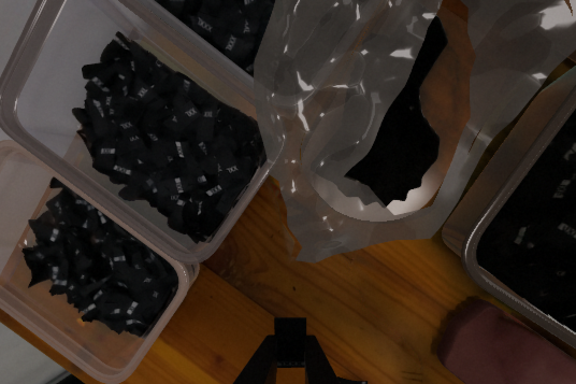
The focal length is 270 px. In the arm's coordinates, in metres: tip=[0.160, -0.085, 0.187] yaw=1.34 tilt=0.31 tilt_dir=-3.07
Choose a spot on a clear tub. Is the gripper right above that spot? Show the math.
Clear tub: pixel (462, 230)
Going straight down, the gripper lands at: (310, 268)
Gap right in the picture ≈ 0.100 m
Gap up in the picture ≈ 0.039 m
Picture right, in the arm's axes = (cos(yaw), sin(yaw)) = (cos(1.34), sin(1.34)) = (0.229, 0.973)
Picture up, in the arm's axes = (-sin(yaw), cos(yaw)) = (-0.973, 0.229)
Move = gap right × picture right + gap up × picture up = 0.100 × (0.229, 0.973) + 0.039 × (-0.973, 0.229) = (-0.015, 0.106) m
Goal = tip + move = (0.160, -0.085) + (-0.015, 0.106) = (0.145, 0.021) m
Length of the move = √((-0.015)² + 0.106²) = 0.107 m
Lined up (within 0.02 m)? 0.107 ≥ 0.02, so no
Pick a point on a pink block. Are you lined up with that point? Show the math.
Pink block: pixel (487, 358)
Going straight down, the gripper lands at: (310, 268)
Gap right in the picture ≈ 0.137 m
Gap up in the picture ≈ -0.061 m
Picture right, in the arm's axes = (cos(yaw), sin(yaw)) = (cos(1.34), sin(1.34)) = (0.229, 0.973)
Picture up, in the arm's axes = (-sin(yaw), cos(yaw)) = (-0.973, 0.229)
Move = gap right × picture right + gap up × picture up = 0.137 × (0.229, 0.973) + (-0.061) × (-0.973, 0.229) = (0.091, 0.119) m
Goal = tip + move = (0.160, -0.085) + (0.091, 0.119) = (0.251, 0.034) m
Length of the move = √(0.091² + 0.119²) = 0.150 m
Lined up (within 0.02 m)? 0.150 ≥ 0.02, so no
